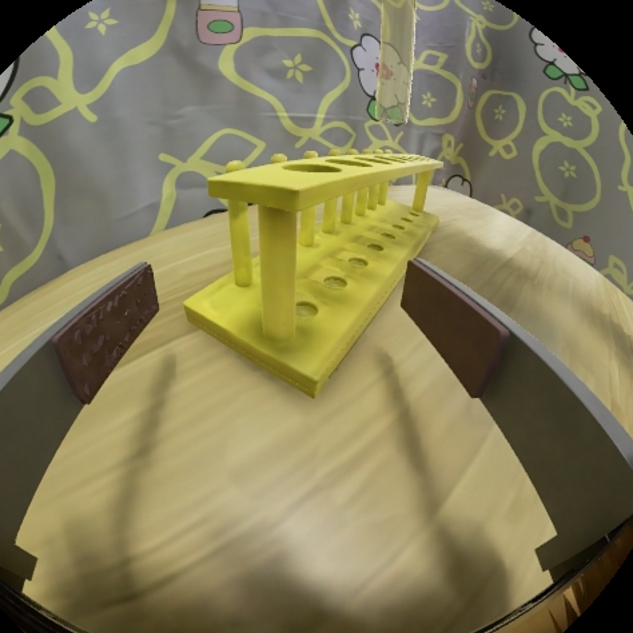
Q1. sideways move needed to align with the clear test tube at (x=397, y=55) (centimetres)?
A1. 6.3 centimetres to the right

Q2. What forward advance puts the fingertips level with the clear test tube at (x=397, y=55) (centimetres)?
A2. 5.6 centimetres

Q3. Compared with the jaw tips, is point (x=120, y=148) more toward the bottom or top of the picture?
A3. top

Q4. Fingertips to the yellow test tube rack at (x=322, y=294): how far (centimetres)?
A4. 4.9 centimetres

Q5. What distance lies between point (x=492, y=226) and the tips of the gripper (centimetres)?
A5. 41.3 centimetres

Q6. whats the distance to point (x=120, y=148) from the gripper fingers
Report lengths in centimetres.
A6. 23.8 centimetres

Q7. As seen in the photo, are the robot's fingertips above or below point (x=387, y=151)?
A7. below

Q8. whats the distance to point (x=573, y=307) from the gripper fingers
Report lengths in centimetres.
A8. 30.3 centimetres

